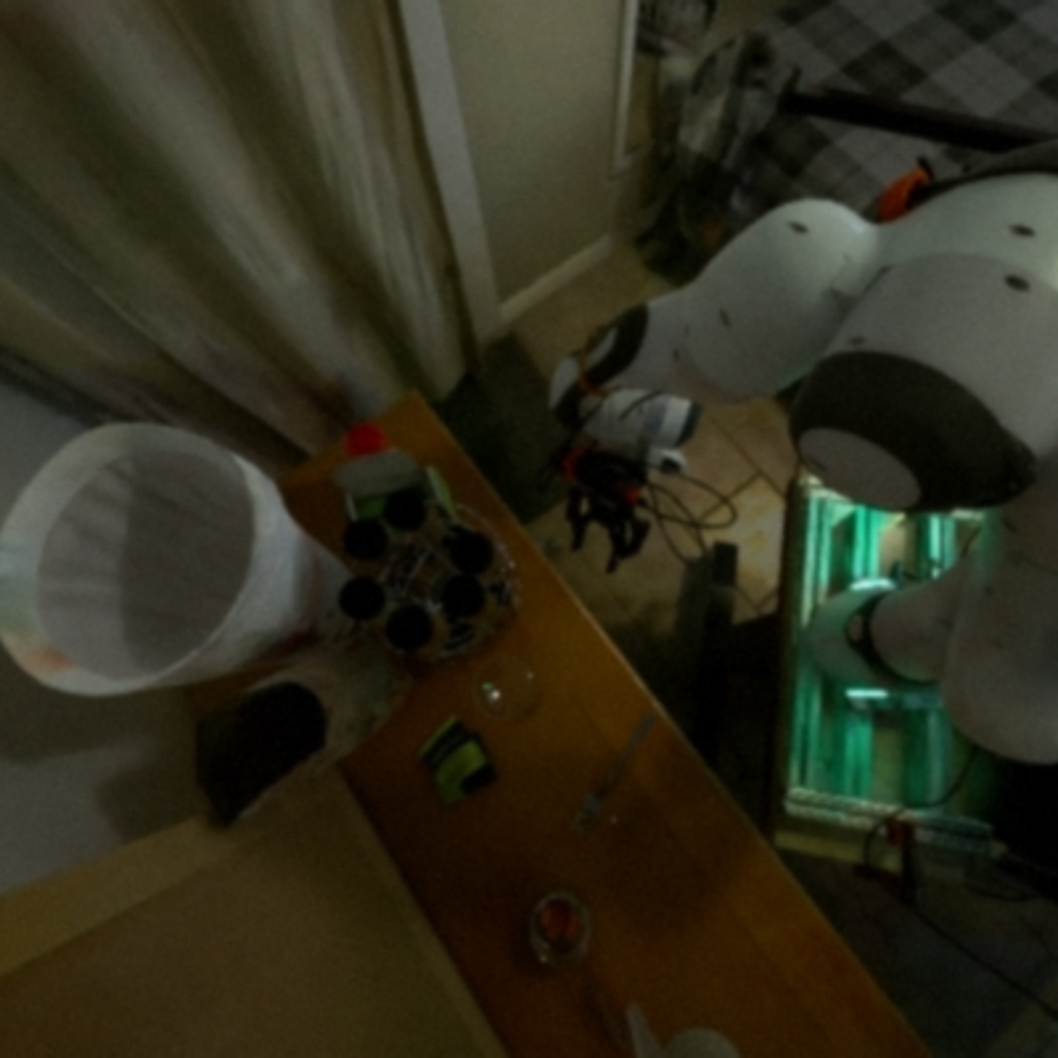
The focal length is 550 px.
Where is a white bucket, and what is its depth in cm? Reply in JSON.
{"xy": [202, 588], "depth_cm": 69.6}
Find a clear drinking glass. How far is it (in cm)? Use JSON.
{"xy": [501, 675], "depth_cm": 75.3}
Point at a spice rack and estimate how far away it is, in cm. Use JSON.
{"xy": [429, 601], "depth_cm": 78.1}
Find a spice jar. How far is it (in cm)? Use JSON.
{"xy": [403, 622], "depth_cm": 54.7}
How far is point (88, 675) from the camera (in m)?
0.47
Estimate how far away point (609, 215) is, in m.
1.84
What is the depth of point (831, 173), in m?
1.26
